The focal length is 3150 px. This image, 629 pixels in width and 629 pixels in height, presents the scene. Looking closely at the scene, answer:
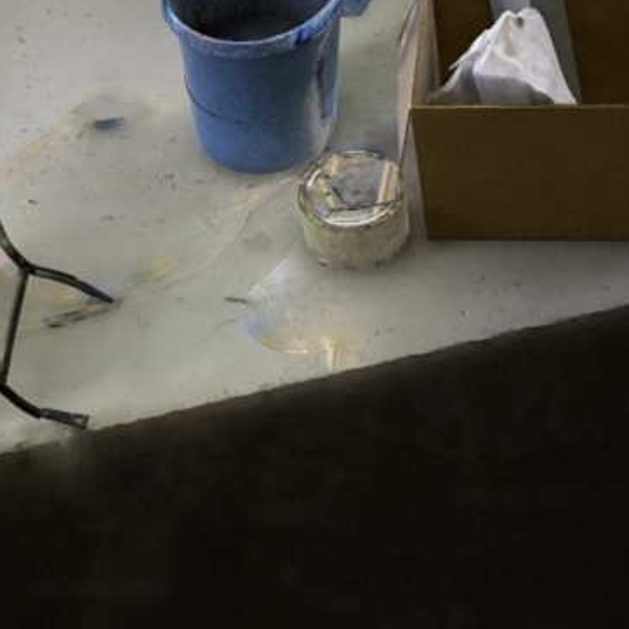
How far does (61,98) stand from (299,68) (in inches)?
18.99

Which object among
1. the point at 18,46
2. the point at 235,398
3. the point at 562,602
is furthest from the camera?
the point at 18,46

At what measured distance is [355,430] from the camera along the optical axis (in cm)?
434.4

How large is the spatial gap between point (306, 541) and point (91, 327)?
1.689ft

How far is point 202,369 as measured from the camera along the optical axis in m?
4.45

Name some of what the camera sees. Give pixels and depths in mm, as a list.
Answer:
- round tin (395, 230): 4517 mm
- blue bucket (282, 61): 4495 mm

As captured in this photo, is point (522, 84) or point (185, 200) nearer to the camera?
point (522, 84)

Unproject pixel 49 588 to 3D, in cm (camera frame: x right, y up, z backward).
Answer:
(-35.6, -36.8, -422.4)

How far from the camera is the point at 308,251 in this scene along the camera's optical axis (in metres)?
4.57

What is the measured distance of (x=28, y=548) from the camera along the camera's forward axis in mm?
4273

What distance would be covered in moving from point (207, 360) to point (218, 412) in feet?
0.32

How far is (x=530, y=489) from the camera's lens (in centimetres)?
424.3

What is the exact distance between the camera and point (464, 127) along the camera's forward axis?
437.0 centimetres

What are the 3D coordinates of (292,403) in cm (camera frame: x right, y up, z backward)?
(-3.0, -12.5, -438.7)

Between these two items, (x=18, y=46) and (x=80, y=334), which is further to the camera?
(x=18, y=46)

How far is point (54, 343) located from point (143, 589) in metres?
0.47

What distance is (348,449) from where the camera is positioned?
14.184 feet

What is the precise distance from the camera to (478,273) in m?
4.51
